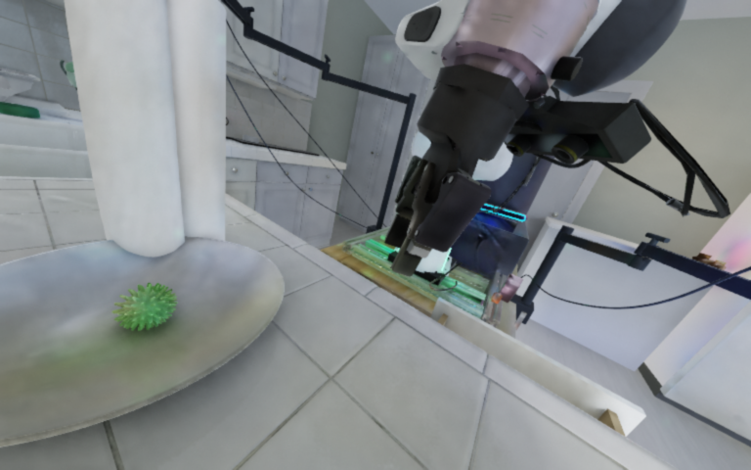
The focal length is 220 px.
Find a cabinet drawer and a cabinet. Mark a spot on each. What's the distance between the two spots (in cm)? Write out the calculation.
Cabinet drawer: pixel (245, 169), depth ≈ 149.4 cm
Cabinet: pixel (318, 190), depth ≈ 208.7 cm
Difference in the image plane ≈ 33.3 cm
Depth difference = 208.7 − 149.4 = 59.3 cm
Straight-line distance = √(difference in the image plane² + depth difference²) = √(33.3² + 59.3²) = 68.0 cm
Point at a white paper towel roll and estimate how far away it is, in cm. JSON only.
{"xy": [153, 99], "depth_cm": 20.7}
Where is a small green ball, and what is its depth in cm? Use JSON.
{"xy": [158, 301], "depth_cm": 18.3}
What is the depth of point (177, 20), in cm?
20.4
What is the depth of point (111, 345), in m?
0.168
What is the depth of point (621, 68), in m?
0.203
